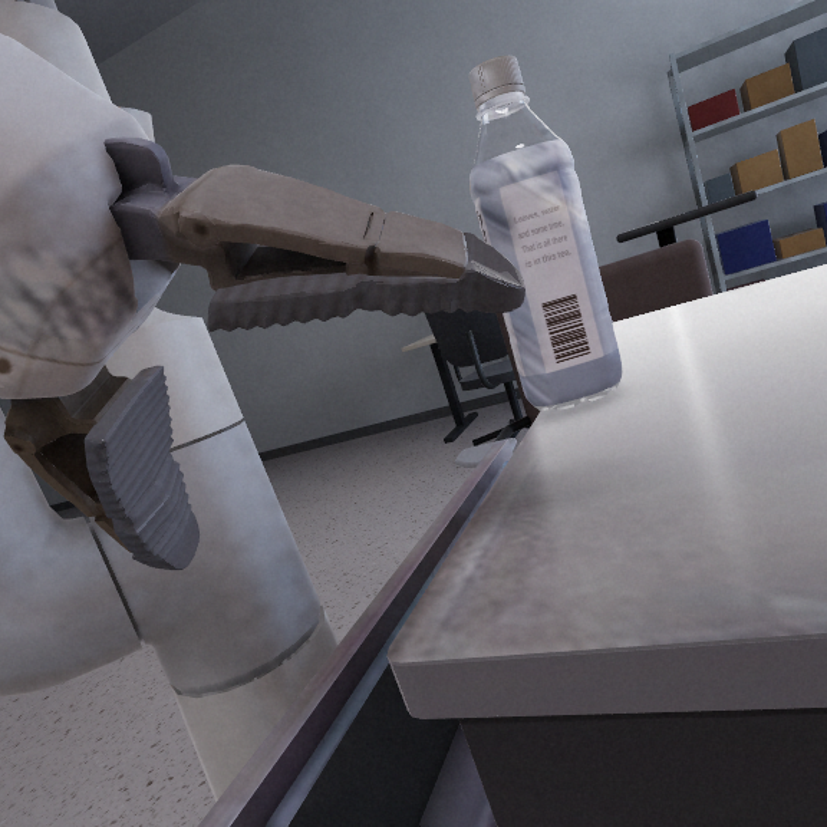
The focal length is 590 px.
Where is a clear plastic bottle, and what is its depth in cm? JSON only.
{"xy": [552, 340], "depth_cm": 34.4}
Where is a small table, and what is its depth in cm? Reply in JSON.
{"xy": [662, 231], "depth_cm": 128.6}
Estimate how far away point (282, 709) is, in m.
0.537
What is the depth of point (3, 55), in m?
0.149
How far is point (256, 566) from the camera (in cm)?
53.3
